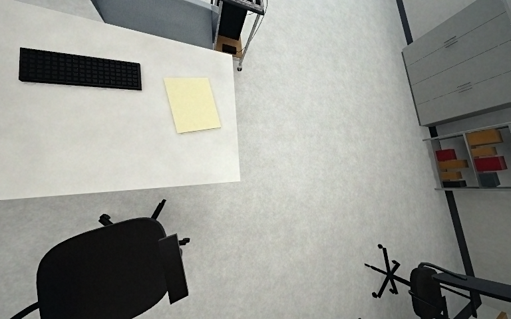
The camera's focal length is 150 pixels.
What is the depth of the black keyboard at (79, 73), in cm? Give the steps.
Physical span ≈ 12.6 cm
Edges: (78, 85), (82, 55)
Span in the image = √((82 − 78)² + (85 − 55)²) = 30 px
Distance = focal length × physical span ÷ span in the image = 150 × 12.6 ÷ 30 = 63.0 cm
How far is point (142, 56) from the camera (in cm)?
70.9
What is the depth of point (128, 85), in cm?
65.3
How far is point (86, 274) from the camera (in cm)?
69.2
